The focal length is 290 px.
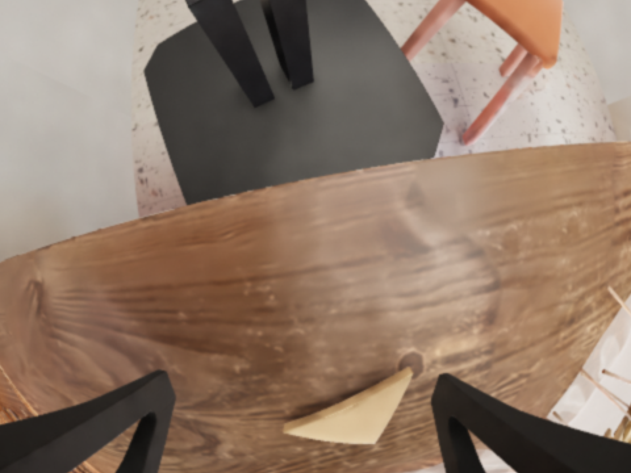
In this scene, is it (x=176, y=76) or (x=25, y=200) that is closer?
(x=25, y=200)

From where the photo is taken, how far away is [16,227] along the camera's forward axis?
14.51 inches

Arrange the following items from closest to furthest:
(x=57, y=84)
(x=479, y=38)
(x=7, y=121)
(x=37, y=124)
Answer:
(x=7, y=121), (x=37, y=124), (x=57, y=84), (x=479, y=38)

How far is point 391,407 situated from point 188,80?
743 millimetres

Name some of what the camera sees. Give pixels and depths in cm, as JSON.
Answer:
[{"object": "beige triangular block", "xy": [380, 398], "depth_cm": 10.8}, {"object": "orange stool", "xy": [529, 7], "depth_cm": 35.8}]

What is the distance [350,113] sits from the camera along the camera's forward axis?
22.84 inches

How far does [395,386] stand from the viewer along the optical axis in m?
0.107

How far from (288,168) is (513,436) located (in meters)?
0.589

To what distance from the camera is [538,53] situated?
0.380m

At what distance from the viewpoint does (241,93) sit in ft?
1.922

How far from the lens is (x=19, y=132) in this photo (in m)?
0.368

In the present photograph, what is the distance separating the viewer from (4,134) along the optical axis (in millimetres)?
326

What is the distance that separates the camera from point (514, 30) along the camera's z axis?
379 millimetres

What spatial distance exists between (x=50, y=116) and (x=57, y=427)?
82.4cm

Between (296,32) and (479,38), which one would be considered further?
(479,38)

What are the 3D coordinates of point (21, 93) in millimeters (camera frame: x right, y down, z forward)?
(-676, -327, 357)

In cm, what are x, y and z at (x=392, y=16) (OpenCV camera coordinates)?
(27.5, -77.8, 79.4)

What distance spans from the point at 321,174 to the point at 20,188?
678 millimetres
